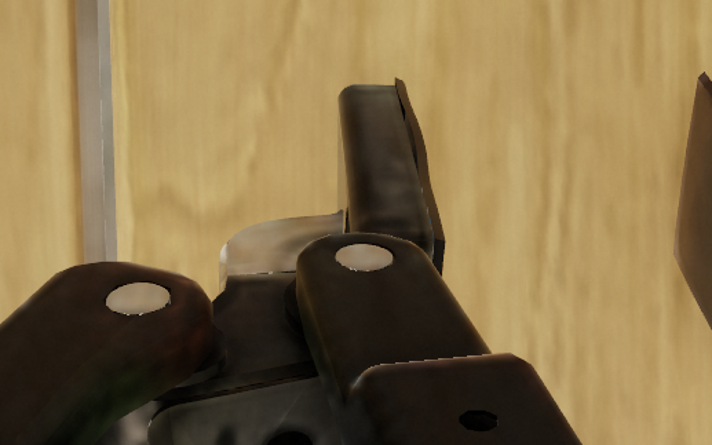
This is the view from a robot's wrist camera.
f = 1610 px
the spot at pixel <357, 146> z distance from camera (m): 0.154
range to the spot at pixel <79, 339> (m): 0.117
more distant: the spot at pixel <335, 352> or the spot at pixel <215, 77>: spot at pixel <215, 77>
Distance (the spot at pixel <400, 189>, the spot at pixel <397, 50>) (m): 0.074
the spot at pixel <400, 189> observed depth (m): 0.145
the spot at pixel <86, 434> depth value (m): 0.110
